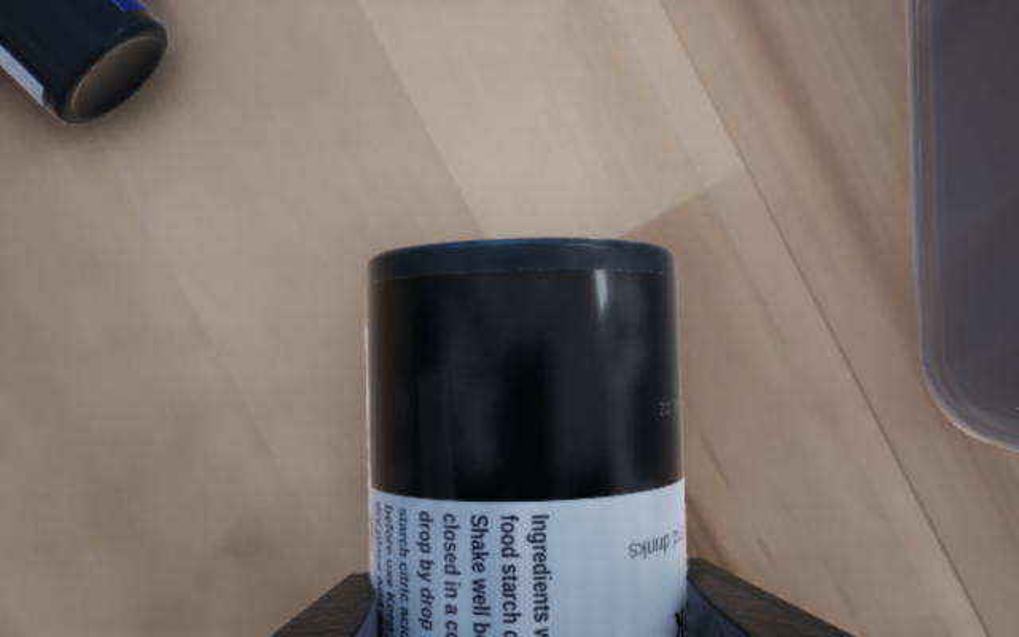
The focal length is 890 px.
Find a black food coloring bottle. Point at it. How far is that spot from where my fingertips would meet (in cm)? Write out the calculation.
Where the fingertips would meet: at (526, 615), depth ≈ 10.4 cm
Black food coloring bottle: at (556, 465), depth ≈ 8.4 cm
Ahead = object depth − fingertip depth = 8.4 − 10.4 = -2.0 cm
Right of the fingertips ≈ 0.2 cm
Down from the fingertips ≈ -2.1 cm
Total distance = √(ahead² + right² + down²) = √((-2.0)² + 0.2² + (-2.1)²) = 2.9 cm
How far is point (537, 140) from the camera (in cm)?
14.3
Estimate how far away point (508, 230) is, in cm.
14.2
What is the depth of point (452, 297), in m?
0.086
